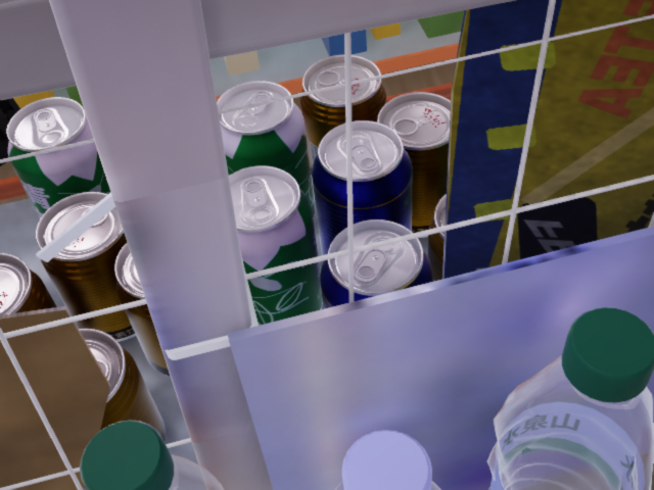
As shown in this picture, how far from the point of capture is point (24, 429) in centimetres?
39.1

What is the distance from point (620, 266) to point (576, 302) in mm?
24

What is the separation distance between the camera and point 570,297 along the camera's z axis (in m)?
0.343

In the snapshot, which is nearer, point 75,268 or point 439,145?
point 75,268

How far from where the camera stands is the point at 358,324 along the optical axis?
0.319m

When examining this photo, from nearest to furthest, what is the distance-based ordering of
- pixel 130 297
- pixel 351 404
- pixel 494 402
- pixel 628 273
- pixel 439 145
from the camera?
pixel 628 273
pixel 351 404
pixel 494 402
pixel 130 297
pixel 439 145

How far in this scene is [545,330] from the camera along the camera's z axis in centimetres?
35.7

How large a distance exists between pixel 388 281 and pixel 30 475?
8.47 inches

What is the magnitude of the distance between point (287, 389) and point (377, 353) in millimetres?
41

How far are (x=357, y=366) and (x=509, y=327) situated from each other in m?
0.068

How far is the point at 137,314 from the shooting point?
49.6 cm

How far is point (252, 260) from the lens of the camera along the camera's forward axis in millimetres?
493

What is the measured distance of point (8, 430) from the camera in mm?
391

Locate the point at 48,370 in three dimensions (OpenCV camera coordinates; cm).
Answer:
(-12.5, 5.6, 36.3)

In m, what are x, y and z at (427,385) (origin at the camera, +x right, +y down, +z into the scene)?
(0.045, 0.064, 0.367)

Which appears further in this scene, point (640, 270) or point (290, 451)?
point (290, 451)

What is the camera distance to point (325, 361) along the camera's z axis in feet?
1.090

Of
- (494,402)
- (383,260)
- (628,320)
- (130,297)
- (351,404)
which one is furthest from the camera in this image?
(130,297)

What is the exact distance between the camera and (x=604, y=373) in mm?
275

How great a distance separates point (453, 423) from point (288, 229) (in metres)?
0.157

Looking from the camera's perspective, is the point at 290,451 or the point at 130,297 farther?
the point at 130,297

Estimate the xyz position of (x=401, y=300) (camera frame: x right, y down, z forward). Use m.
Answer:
(0.029, 0.022, 0.314)

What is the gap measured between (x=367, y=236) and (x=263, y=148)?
11.2cm
